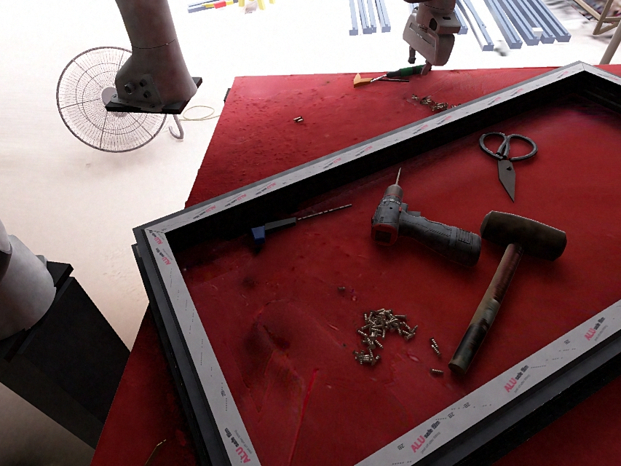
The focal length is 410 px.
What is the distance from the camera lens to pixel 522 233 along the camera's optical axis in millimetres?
690

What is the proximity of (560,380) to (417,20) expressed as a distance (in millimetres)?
922

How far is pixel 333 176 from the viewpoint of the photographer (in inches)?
33.26

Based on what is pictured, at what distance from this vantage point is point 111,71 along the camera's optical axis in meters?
2.21

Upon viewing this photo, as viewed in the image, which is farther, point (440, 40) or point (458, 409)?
point (440, 40)

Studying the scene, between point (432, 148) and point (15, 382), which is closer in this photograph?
point (15, 382)

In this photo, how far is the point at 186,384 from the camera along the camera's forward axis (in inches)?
20.64

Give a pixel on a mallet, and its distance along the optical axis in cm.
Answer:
(536, 238), 68.4 cm

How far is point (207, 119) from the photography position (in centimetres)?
263.2

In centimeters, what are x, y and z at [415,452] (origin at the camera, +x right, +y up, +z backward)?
(11.6, -24.4, -46.1)

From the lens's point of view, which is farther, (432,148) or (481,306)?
(432,148)

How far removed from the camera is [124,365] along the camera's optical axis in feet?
2.74

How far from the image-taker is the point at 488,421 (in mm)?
485

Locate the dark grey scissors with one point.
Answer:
[504, 180]

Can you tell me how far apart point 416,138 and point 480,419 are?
1.965 feet

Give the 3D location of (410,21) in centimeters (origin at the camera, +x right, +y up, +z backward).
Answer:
(27.7, 58.7, -115.0)

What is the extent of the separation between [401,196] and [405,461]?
0.47 metres

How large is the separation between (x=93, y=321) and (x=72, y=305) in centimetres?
7.1

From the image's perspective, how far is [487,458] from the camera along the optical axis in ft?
1.66
